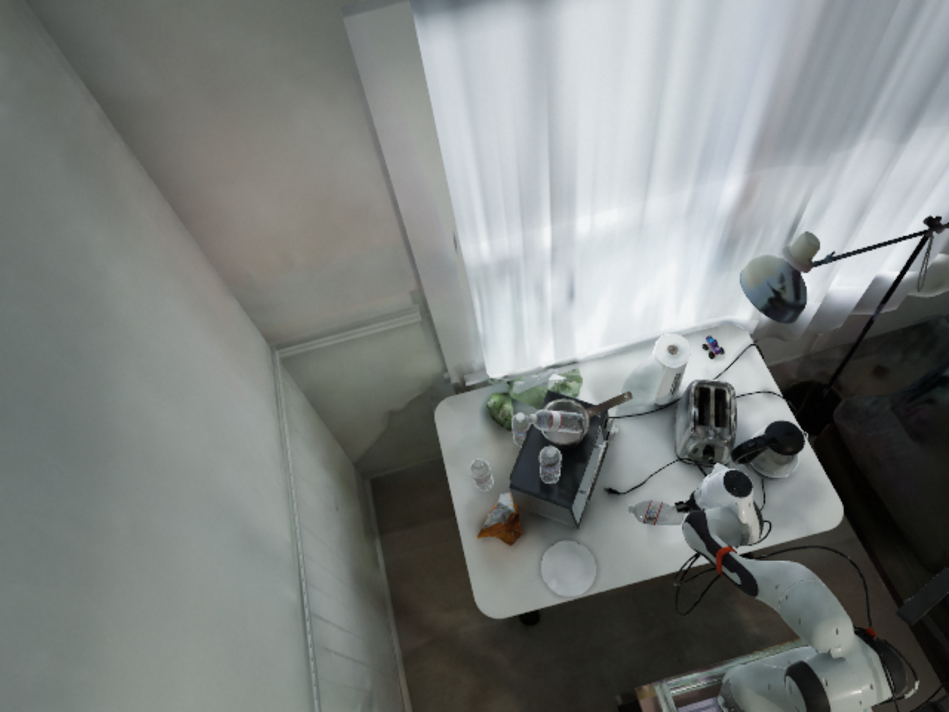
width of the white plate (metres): 0.17
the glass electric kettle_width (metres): 0.16
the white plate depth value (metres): 2.07
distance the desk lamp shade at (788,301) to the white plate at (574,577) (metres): 1.04
